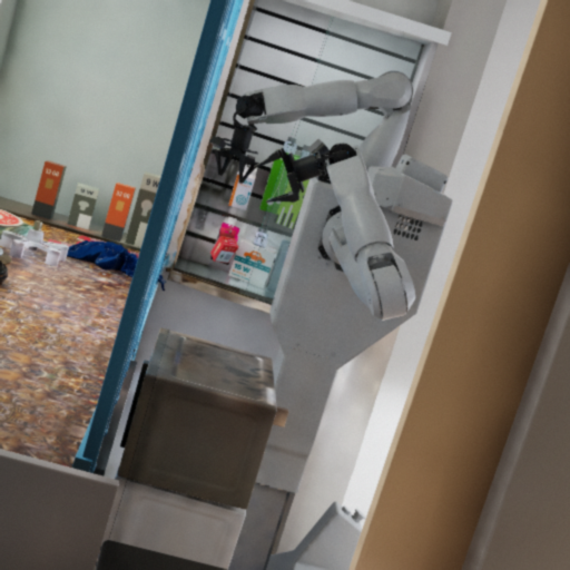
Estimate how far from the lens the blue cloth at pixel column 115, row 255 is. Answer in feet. 10.4 feet
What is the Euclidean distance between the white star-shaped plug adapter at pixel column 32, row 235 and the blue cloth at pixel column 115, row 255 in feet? 0.8 feet
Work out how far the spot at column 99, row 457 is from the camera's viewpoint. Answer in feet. 5.9 feet
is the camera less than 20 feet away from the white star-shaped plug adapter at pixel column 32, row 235 yes
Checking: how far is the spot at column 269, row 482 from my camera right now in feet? 10.8 feet
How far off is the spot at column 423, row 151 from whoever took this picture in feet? 11.6 feet
